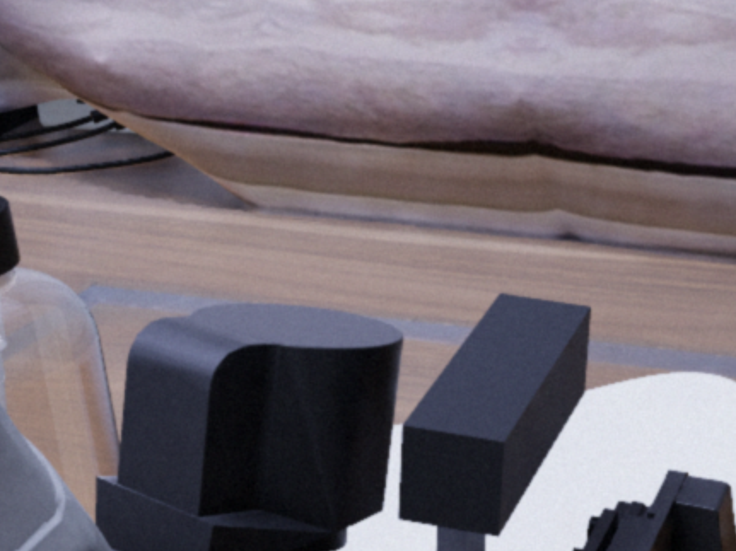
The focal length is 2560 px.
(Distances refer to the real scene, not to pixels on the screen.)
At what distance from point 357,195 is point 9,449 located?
65.2 centimetres

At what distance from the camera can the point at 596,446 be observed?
0.949 meters

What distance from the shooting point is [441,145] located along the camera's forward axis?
117.7 centimetres

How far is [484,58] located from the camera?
113.9cm

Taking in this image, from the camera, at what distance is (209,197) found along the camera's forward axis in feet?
4.300

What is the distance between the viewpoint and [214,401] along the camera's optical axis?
2.108ft

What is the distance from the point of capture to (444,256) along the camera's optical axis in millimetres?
1187

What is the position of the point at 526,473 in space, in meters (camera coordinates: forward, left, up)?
(0.630, -0.039, -0.049)

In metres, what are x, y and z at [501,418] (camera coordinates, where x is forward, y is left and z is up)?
(0.611, -0.032, -0.034)

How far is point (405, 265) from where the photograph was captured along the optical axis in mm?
1183

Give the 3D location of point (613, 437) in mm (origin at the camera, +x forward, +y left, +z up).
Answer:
(951, -91, -60)

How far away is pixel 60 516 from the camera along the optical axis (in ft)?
1.974

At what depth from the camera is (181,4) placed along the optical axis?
122.8cm
